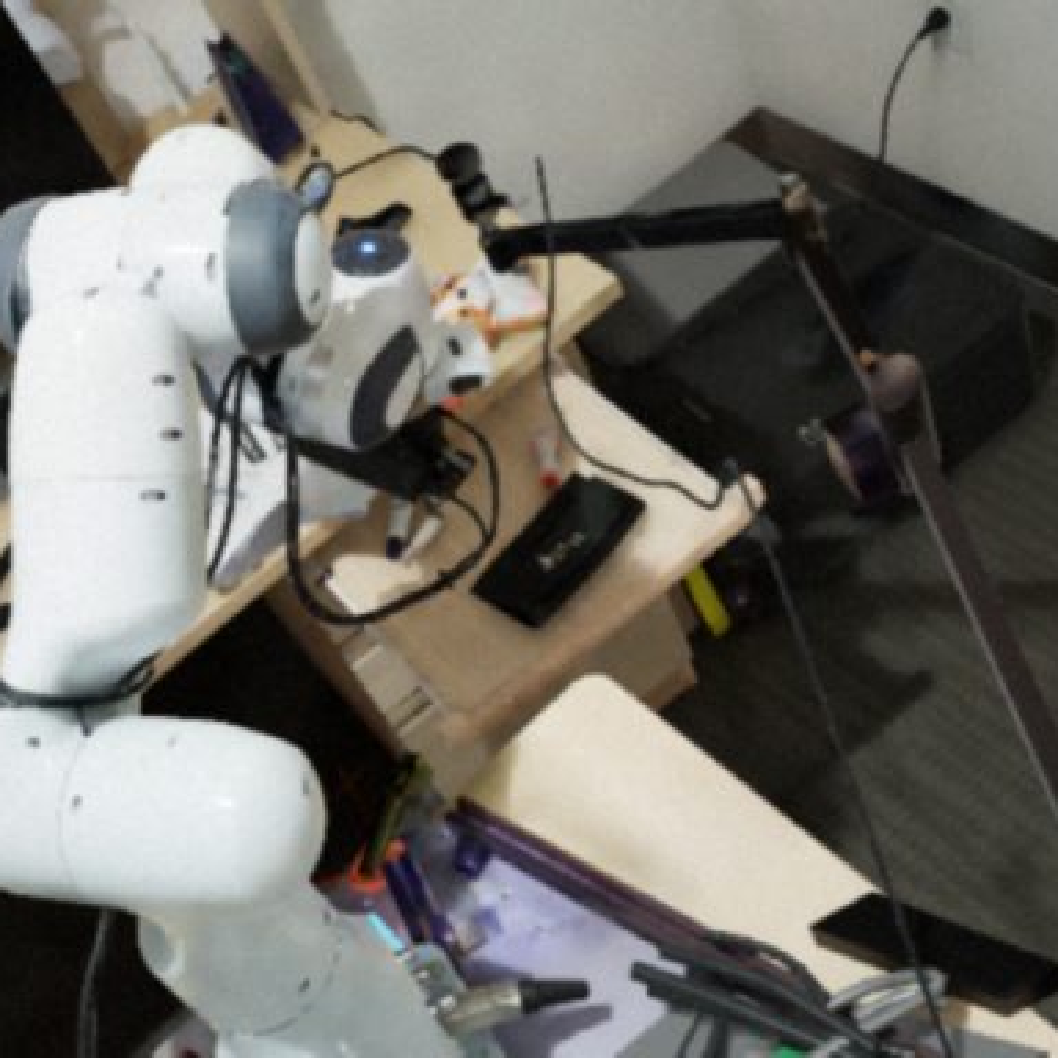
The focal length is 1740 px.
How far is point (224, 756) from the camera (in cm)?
94.4
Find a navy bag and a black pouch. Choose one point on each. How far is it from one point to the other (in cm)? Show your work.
Navy bag: at (252, 106), depth ≈ 210.4 cm
Black pouch: at (588, 524), depth ≈ 168.6 cm
Offset across the image ≈ 62.9 cm
Depth offset = 210.4 − 168.6 = 41.8 cm
Straight-line distance = √(offset across the image² + depth offset²) = √(62.9² + 41.8²) = 75.5 cm
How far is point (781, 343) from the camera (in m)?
2.425
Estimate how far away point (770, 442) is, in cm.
231.8
